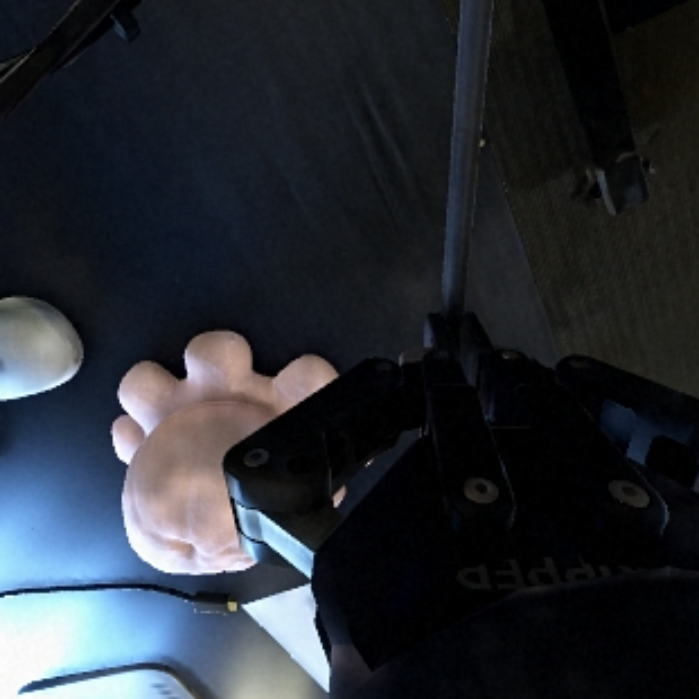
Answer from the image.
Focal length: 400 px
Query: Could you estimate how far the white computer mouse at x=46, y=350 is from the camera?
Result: It's about 25.4 centimeters away.
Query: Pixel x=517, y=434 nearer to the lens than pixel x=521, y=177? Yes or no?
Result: Yes
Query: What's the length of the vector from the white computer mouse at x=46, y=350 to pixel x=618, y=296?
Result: About 113.6 centimeters, straight-line.
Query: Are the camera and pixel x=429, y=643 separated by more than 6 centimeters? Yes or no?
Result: No
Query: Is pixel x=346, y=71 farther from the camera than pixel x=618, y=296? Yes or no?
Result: No
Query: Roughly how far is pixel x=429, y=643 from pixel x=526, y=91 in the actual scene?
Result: They're about 100.3 centimeters apart.
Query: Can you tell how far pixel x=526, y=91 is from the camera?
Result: Depth: 78.9 centimeters.
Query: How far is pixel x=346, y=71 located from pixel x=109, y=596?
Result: Straight line: 49.6 centimeters.
